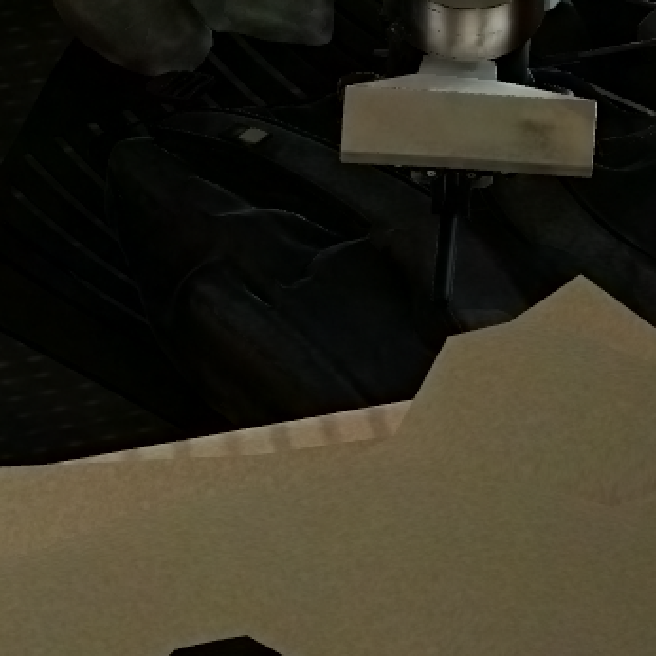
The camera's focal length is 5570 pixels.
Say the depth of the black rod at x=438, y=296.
I'd say 3.0 m.
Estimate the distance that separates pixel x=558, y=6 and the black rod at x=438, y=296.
Looks like 0.6 m.
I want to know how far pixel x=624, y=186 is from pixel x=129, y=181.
approx 0.3 m
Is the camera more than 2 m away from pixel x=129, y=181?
yes
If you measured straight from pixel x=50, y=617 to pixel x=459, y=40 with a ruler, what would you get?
Roughly 1.0 m in a straight line.
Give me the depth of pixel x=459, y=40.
Maybe 2.9 m.
